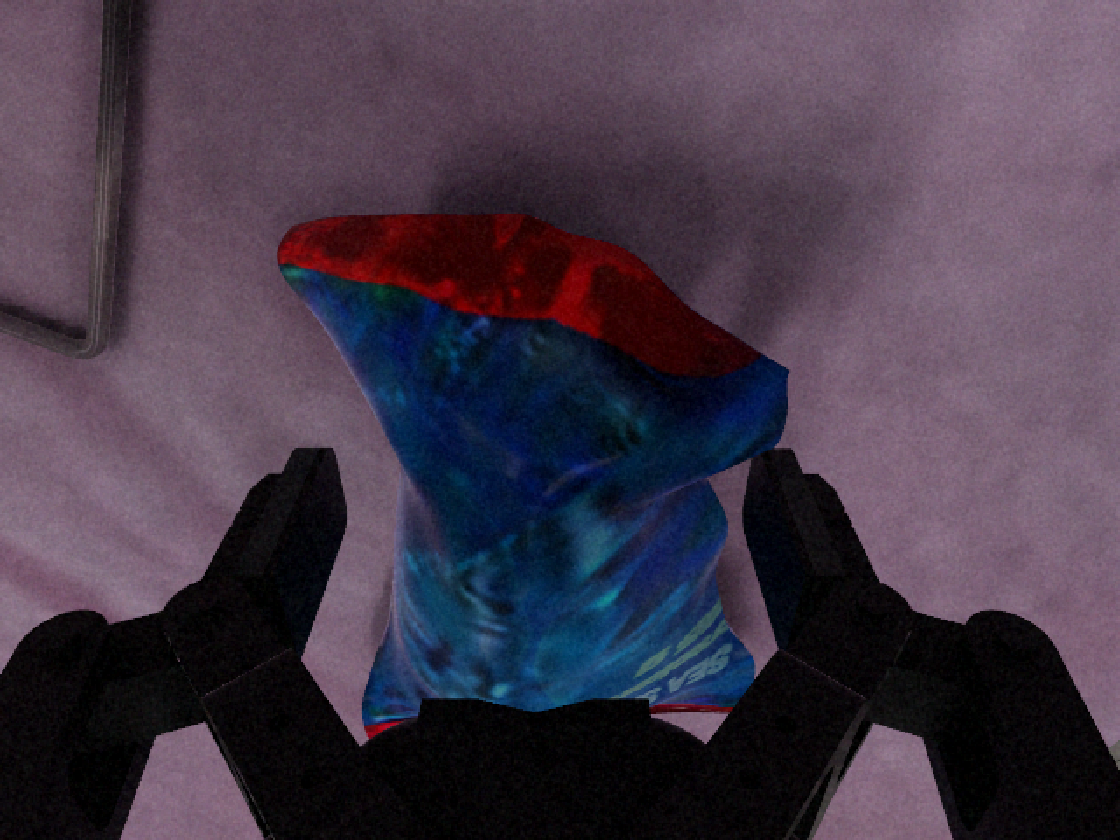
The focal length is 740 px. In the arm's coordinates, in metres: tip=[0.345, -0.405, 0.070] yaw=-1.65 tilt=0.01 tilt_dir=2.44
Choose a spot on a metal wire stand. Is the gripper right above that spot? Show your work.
Metal wire stand: at (11, 324)
Going straight down, the gripper lands at: (546, 391)
Offset right in the picture ≈ -0.123 m
Offset up in the picture ≈ 0.020 m
Picture right, in the arm's axes = (cos(yaw), sin(yaw)) = (cos(-1.65), sin(-1.65)) = (-0.079, -0.997)
Picture up, in the arm's axes = (-sin(yaw), cos(yaw)) = (0.997, -0.079)
Move = offset right × picture right + offset up × picture up = -0.123 × (-0.079, -0.997) + 0.020 × (0.997, -0.079) = (0.030, 0.121) m
New position = tip + move = (0.345, -0.405) + (0.030, 0.121) = (0.375, -0.284) m
Distance to move = √(0.030² + 0.121²) = 0.125 m
Lined up (within 0.02 m)? 0.125 ≥ 0.02, so no
